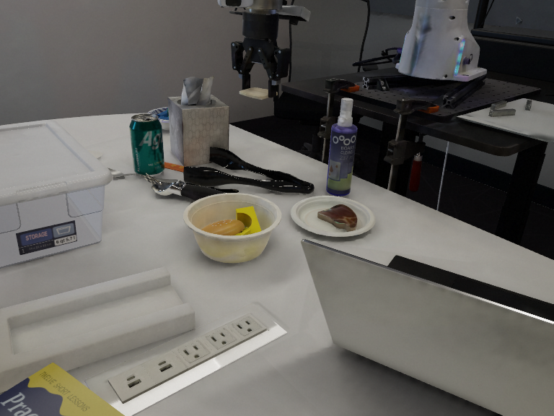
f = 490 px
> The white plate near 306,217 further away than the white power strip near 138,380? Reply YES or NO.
YES
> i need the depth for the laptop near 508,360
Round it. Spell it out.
forty centimetres
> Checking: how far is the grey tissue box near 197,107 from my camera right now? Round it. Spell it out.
one hundred five centimetres
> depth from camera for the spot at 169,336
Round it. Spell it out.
sixty centimetres
